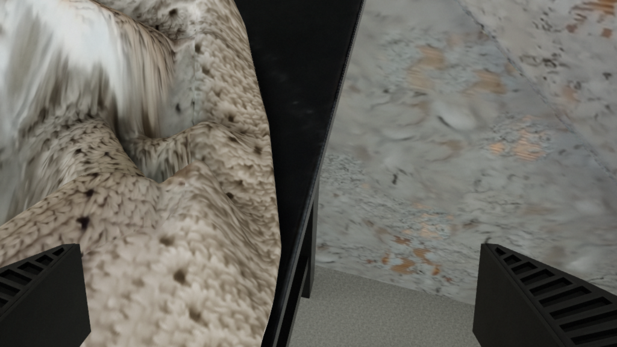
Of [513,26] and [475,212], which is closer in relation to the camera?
[513,26]

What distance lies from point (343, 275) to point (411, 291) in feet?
0.465

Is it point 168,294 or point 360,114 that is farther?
point 360,114

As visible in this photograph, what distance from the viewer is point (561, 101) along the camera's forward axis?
61.3cm

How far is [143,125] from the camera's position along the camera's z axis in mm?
297

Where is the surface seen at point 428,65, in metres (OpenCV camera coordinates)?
(0.143, -0.129, 0.628)

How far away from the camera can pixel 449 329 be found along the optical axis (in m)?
1.026

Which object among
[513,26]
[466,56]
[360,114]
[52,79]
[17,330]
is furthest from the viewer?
[360,114]

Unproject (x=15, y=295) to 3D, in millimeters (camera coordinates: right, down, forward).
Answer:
(-64, 27, 115)

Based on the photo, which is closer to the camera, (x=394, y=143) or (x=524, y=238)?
(x=394, y=143)

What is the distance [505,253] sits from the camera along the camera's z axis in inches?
5.35

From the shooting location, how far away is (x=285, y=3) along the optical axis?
0.426 meters

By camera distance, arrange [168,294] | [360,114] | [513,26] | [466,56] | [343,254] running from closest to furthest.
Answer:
[168,294], [513,26], [466,56], [360,114], [343,254]

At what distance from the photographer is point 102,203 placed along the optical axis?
8.37 inches

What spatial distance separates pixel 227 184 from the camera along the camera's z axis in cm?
29.9

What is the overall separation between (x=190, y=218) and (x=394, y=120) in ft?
1.728

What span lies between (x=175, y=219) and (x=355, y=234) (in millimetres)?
761

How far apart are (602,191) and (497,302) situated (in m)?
0.680

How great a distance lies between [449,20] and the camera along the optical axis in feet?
1.879

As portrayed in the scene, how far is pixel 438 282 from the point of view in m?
1.019

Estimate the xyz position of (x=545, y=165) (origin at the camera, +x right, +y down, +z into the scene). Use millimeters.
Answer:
(317, -10, 703)

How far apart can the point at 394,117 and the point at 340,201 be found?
23.1cm

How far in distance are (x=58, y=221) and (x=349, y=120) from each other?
55.9cm
